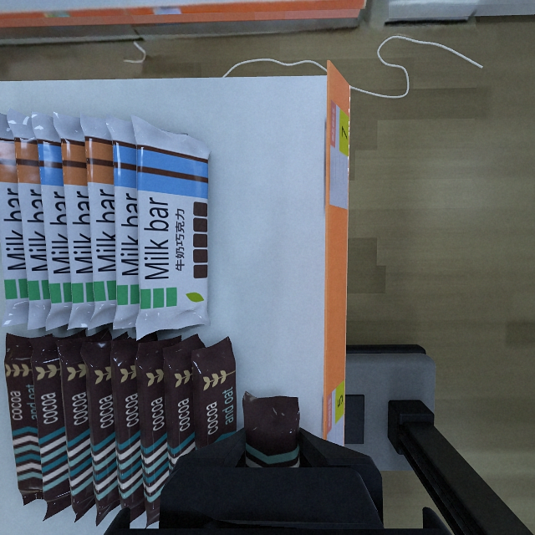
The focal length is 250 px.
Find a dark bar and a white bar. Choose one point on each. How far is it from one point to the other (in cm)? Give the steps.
Dark bar: pixel (156, 463), depth ≈ 19.2 cm
White bar: pixel (178, 174), depth ≈ 18.3 cm
Difference across the image ≈ 21.9 cm
Depth difference = 19.2 − 18.3 = 0.9 cm
Total distance = √(difference across the image² + depth difference²) = √(21.9² + 0.9²) = 21.9 cm
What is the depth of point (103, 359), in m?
0.190
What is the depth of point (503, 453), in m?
1.179
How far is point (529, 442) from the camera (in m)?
1.173
